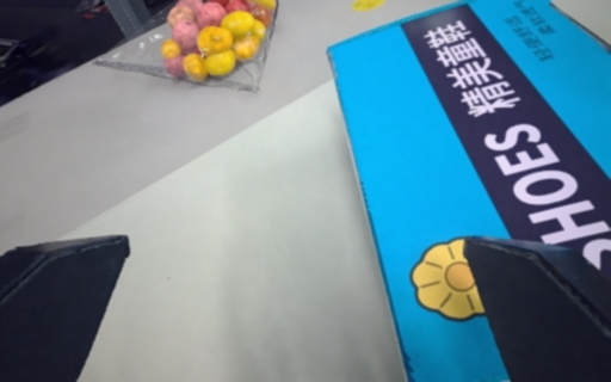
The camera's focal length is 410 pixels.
1. How far in front of the tool tip does point (x=155, y=232) sit along the tool axis, ignoring sideways offset? Roughly is fine.
0.22 meters
2. to reach point (x=156, y=166) do the jaws go right?
No
3. From fingertips to point (x=20, y=209), what's the distance? Roughly is fine.
0.44 meters
4. How far forward until the jaws are level with point (x=156, y=166)? Roughly is fine.
0.31 meters
